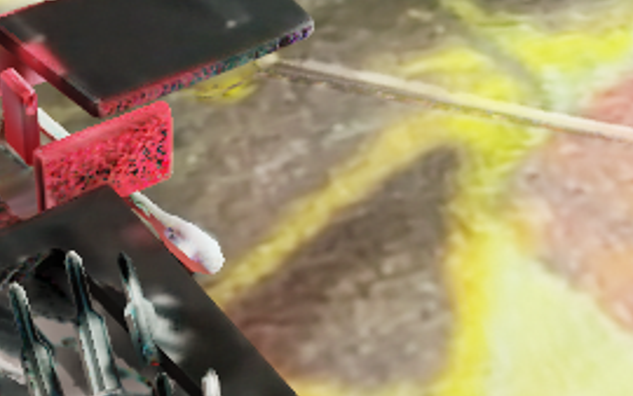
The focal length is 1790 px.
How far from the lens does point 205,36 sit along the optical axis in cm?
24.7

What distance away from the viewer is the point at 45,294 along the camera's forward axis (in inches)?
9.12

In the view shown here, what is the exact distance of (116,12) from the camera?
0.248m

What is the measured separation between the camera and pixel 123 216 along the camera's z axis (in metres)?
0.237

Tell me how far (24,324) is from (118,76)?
3.8 cm

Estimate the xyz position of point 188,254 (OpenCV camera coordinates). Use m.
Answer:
(-0.018, 0.008, 0.257)

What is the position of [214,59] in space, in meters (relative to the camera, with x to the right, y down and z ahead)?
(-0.014, -0.019, 0.244)

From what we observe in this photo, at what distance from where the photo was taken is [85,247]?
23.3 cm

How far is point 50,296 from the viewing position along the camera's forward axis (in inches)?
9.11

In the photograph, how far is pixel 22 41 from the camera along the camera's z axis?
9.48 inches

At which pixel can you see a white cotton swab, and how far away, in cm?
(172,235), 25.9 cm

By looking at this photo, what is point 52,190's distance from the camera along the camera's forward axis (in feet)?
0.773

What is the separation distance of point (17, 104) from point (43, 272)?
0.076 feet
